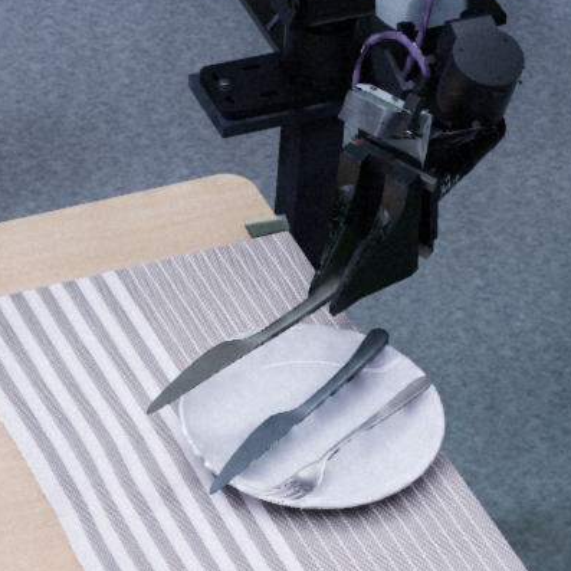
Checking: how far is the table knife at pixel (x=200, y=366) from my camera right now in metres? Digits only.
2.3
How far back from the lens is the silver fork at pixel (x=307, y=479) in metres? Digits only.
2.3
From where this photo was taken, how far away is pixel (x=568, y=440) in metres? Digits only.
3.3
Does pixel (x=537, y=183) fall at a range of less than 8 metres from the camera? Return a boolean.
True
I'm trying to tell which is farther from the camera, pixel (x=506, y=532) or pixel (x=391, y=253).
pixel (x=506, y=532)
How far is pixel (x=386, y=26) from me, looking through this camera in metres? Digits only.
2.4
How far back from the lens is pixel (x=381, y=276) in metres? Digits only.
2.4
